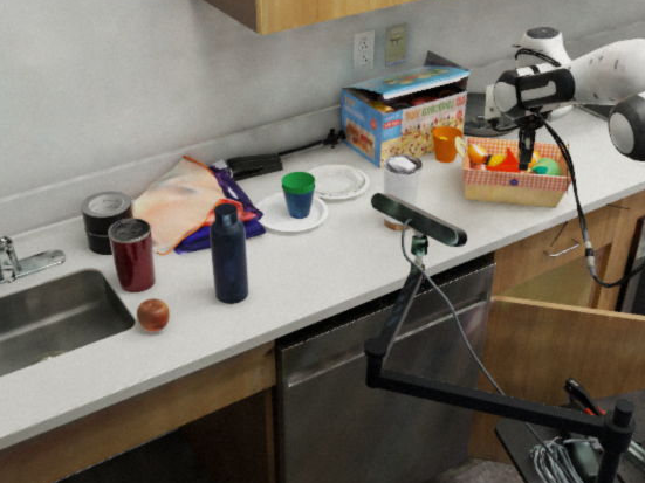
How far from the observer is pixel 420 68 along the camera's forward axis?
2.357 metres

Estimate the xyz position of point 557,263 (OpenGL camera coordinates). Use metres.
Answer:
(0.610, -0.058, -2.180)

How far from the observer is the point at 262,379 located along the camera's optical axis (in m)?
1.775

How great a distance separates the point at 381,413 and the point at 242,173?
2.323 feet

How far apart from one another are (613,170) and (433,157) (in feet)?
1.558

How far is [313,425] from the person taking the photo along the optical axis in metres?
1.911

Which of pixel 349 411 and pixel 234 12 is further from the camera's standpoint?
pixel 349 411

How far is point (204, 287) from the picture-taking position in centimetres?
180.9

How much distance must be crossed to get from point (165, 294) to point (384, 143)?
2.441 ft

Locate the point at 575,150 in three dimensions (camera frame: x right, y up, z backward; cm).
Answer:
(69.9, 25.2, -232.2)

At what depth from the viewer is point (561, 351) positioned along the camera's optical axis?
2126 millimetres

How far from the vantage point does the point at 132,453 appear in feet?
8.342

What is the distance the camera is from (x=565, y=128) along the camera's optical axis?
7.983 feet

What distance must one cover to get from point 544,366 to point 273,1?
116.0cm

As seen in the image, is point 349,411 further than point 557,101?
Yes

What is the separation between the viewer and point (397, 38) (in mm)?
2324
